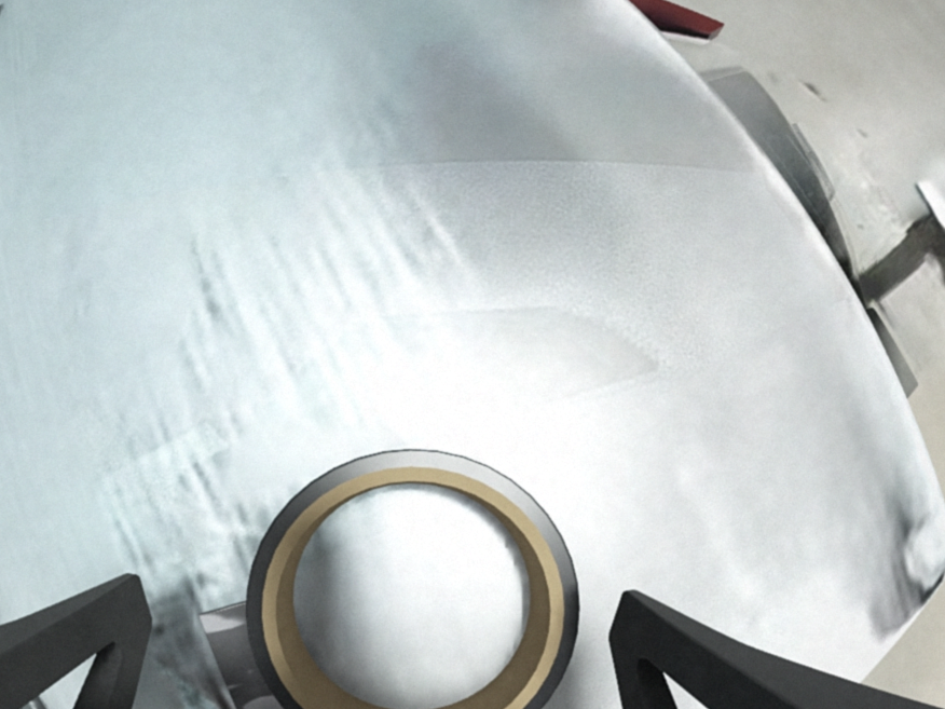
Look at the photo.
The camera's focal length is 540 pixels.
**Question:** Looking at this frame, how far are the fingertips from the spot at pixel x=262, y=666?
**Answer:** Approx. 4.4 centimetres.

